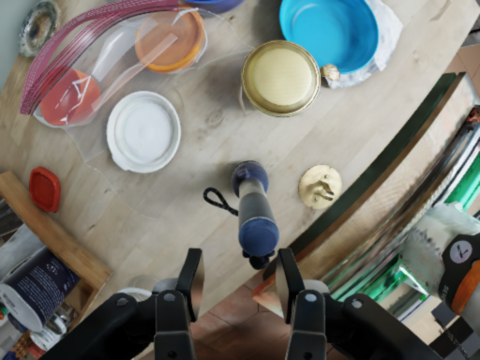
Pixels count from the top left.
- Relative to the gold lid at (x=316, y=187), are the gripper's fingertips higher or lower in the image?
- lower
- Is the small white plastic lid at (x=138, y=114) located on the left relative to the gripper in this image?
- yes
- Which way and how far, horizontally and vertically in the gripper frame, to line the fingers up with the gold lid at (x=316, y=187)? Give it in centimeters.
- 10 cm right; 1 cm down
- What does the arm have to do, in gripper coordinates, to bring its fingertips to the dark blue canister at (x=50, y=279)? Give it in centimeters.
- 26 cm left; 12 cm down; 8 cm forward
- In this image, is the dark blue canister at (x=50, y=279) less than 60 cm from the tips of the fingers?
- yes
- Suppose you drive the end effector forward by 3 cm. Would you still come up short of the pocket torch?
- no
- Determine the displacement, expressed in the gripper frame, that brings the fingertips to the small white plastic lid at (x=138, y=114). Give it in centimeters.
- 12 cm left; 8 cm up; 17 cm forward
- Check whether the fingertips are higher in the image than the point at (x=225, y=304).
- yes
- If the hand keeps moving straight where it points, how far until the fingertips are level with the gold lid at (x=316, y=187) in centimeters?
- 17 cm
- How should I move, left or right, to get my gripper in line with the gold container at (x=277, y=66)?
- right
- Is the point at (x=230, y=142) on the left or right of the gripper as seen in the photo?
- left
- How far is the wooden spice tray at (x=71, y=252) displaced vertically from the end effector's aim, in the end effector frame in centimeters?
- 11 cm down
